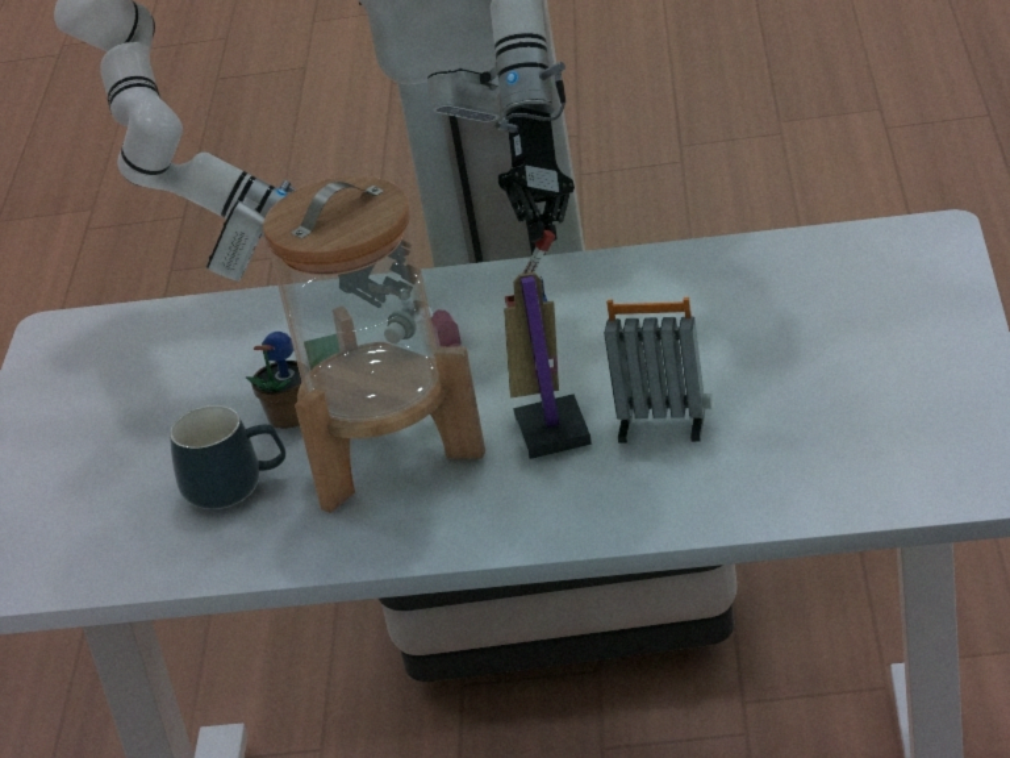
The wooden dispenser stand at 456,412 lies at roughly 2.5 meters from the camera.
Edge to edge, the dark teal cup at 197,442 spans 0.1 meters.
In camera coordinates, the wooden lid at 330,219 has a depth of 2.3 meters.
